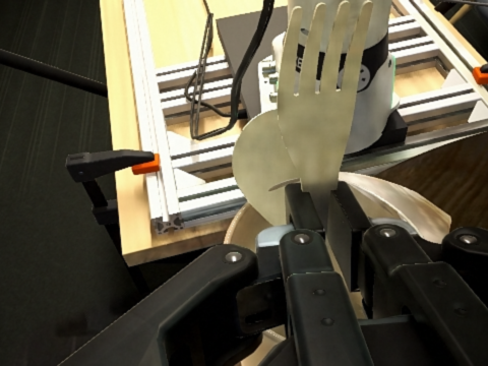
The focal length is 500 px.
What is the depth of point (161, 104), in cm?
75.0
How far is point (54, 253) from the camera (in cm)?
156.8
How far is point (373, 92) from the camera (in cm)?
57.9
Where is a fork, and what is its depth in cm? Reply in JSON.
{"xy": [313, 129], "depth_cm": 15.8}
